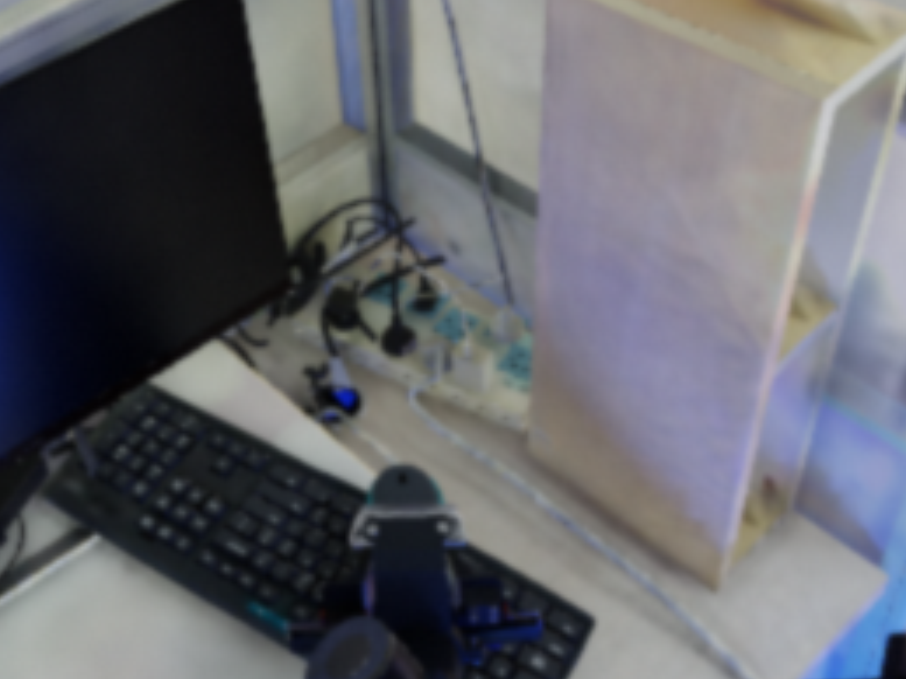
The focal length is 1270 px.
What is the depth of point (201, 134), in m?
1.01
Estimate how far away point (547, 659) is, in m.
0.93
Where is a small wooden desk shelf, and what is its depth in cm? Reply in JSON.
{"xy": [732, 85], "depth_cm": 76.5}
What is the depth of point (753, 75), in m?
0.75
